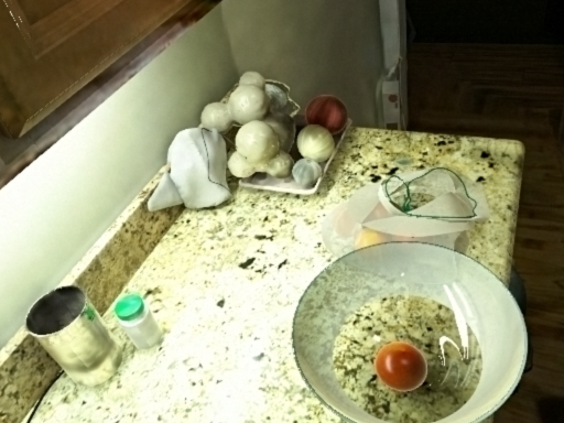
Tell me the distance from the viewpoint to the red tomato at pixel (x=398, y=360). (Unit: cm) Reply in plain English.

The distance between the camera and the red tomato at pixel (x=398, y=360) comes out to 65.1 centimeters.

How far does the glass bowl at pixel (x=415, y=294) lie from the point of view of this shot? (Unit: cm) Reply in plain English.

The camera depth at the glass bowl at pixel (x=415, y=294) is 76.2 centimeters.

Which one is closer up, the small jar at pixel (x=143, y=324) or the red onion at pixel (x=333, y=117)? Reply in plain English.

Of the two, the small jar at pixel (x=143, y=324) and the red onion at pixel (x=333, y=117), the one nearest the camera is the small jar.

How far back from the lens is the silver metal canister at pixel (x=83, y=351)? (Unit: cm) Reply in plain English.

The distance from the camera to the silver metal canister at pixel (x=83, y=351) is 74.2 centimeters.

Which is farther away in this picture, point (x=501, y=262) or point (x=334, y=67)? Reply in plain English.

Checking point (x=501, y=262) against point (x=334, y=67), the farther from the camera turns out to be point (x=334, y=67).

